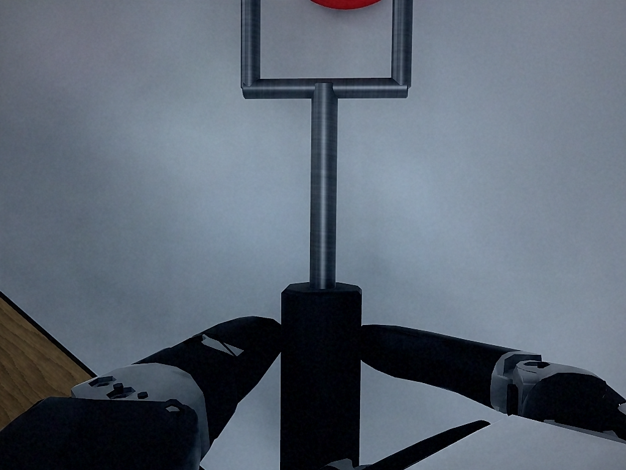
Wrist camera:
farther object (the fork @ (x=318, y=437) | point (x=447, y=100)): point (x=447, y=100)
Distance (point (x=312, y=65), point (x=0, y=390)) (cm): 18.4
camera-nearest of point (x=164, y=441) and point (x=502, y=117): point (x=164, y=441)
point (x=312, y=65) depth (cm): 24.4
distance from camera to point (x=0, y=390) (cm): 26.0
